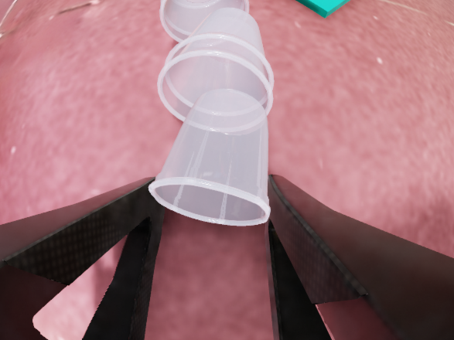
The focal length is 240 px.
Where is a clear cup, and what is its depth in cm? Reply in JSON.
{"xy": [227, 185], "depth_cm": 5.7}
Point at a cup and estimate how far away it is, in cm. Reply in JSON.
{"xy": [232, 28], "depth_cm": 7.6}
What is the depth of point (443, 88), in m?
0.122
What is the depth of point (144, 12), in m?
0.124
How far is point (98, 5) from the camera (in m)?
0.127
